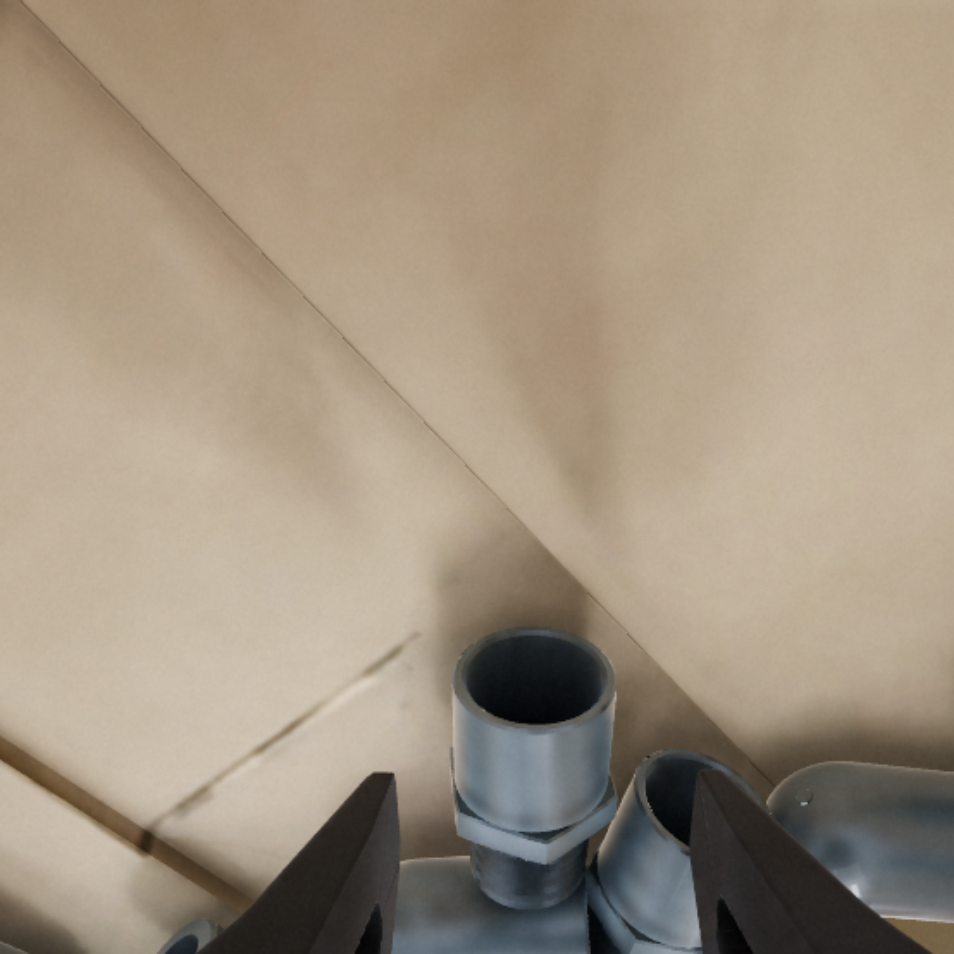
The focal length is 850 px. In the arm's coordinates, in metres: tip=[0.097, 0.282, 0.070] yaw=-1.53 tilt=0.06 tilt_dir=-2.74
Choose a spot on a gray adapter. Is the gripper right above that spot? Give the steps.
Gray adapter: pixel (563, 700)
Spot straight below the gripper: (541, 730)
Error right in the image ≈ 0.005 m
Error up in the image ≈ -0.013 m, ignoring height (the point only appears above the landing spot because of the viewpoint)
Image right, in the arm's axes = (cos(yaw), sin(yaw)) = (cos(-1.53), sin(-1.53)) = (0.041, -0.999)
Image up, in the arm's axes = (-sin(yaw), cos(yaw)) = (0.999, 0.041)
Move = error right × image right + error up × image up = 0.005 × (0.041, -0.999) + (-0.013) × (0.999, 0.041) = (-0.013, -0.006) m
Goal = tip + move = (0.097, 0.282) + (-0.013, -0.006) = (0.084, 0.276) m
Distance to move = √((-0.013)² + (-0.006)²) = 0.014 m
Lined up (within 0.02 m)? 0.014 < 0.02, so yes
